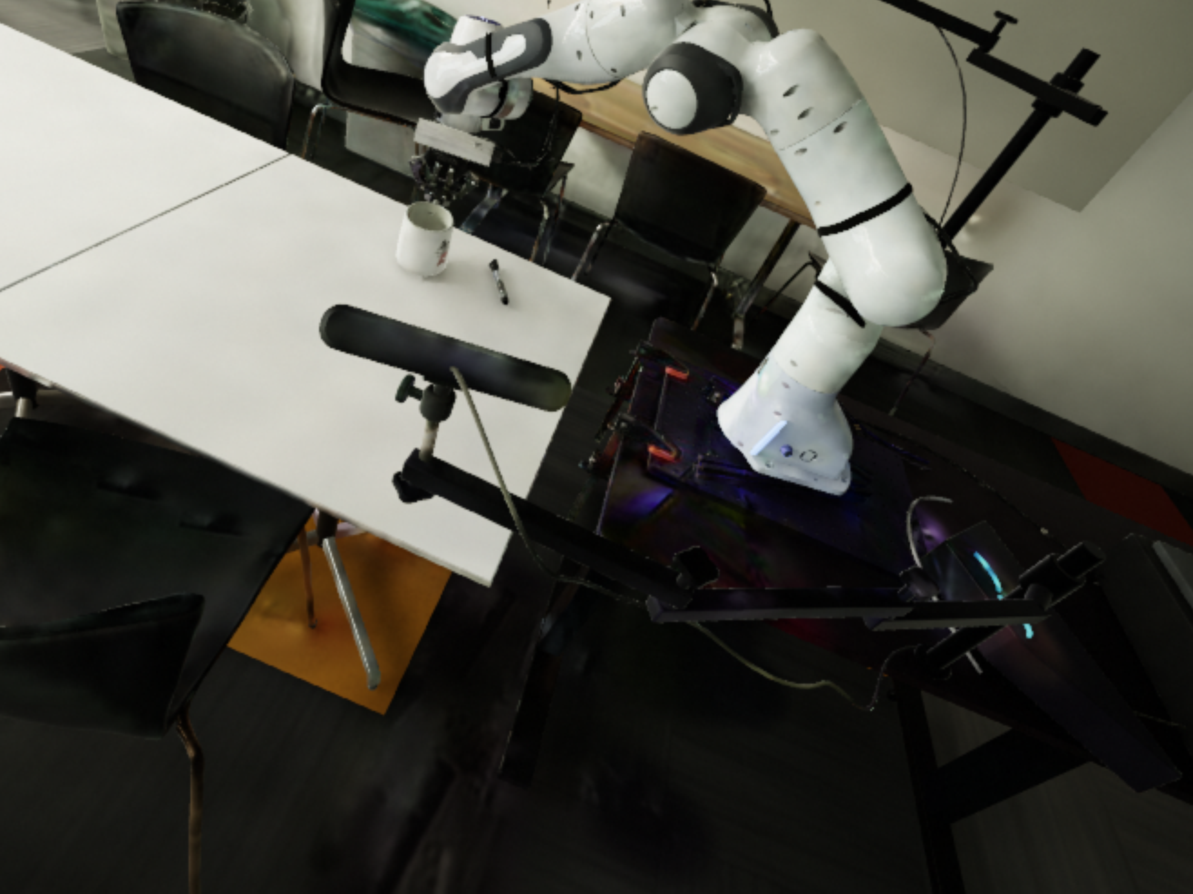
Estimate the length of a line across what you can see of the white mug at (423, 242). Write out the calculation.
True size ≈ 13.6 cm
Opposite edges: (417, 275), (432, 203)
Size in pixels = sqrt((432 - 417)^2 + (275 - 203)^2) = 74 px
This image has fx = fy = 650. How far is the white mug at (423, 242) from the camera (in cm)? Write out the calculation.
Distance = focal length * true size / size in pixels = 650 * 13.6 / 74 = 119.5 cm
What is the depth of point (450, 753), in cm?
129.9
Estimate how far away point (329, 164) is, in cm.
291.7
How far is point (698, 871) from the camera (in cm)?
128.9
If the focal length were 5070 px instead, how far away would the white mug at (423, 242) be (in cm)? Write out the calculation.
Distance = focal length * true size / size in pixels = 5070 * 13.6 / 74 = 931.8 cm
